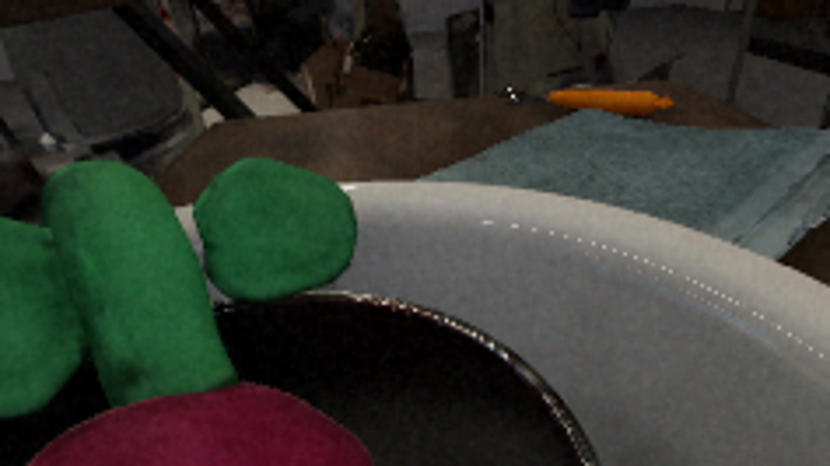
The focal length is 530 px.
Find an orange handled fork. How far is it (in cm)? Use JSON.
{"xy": [621, 103], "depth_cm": 40.7}
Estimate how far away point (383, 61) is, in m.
2.04
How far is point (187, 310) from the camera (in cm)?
8.5
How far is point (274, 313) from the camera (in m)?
0.10
